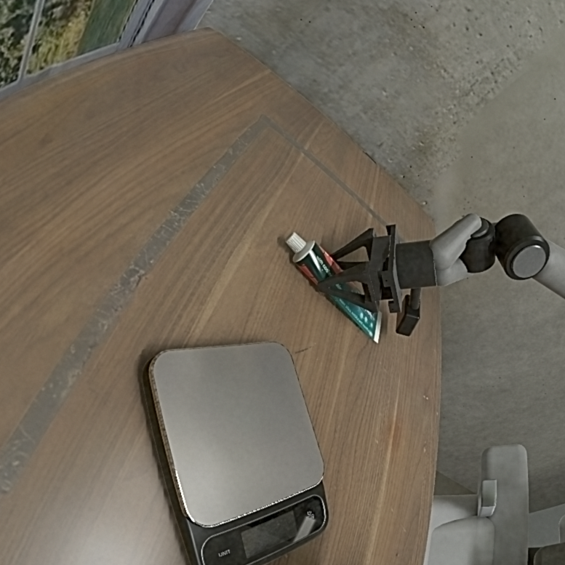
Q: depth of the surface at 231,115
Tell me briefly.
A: The range from the camera to the surface at 231,115 is 573 mm.
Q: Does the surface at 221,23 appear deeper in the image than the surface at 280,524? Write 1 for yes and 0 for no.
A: 1
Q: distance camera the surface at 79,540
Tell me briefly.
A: The surface at 79,540 lies at roughly 197 mm from the camera.
